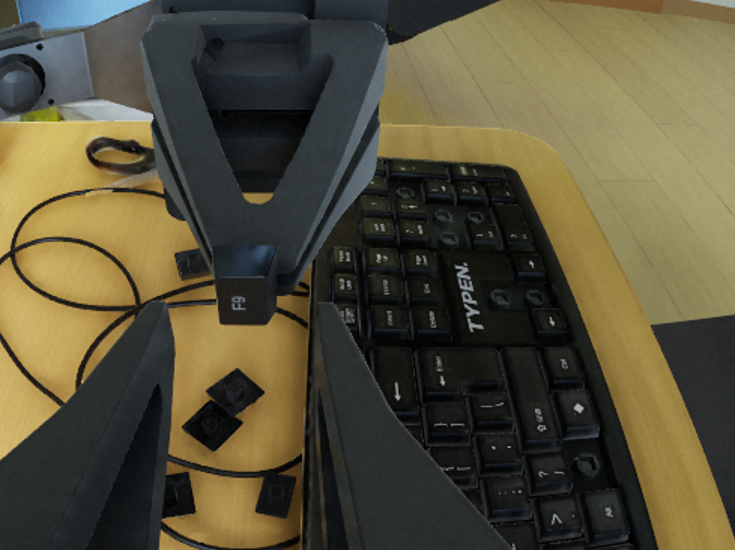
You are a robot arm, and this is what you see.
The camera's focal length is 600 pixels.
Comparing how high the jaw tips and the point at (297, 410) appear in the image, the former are higher.
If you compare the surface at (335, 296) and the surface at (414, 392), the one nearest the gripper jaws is the surface at (414, 392).
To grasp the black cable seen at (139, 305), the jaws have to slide left.
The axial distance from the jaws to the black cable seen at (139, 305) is 11.2 cm.
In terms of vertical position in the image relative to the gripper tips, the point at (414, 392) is further down.
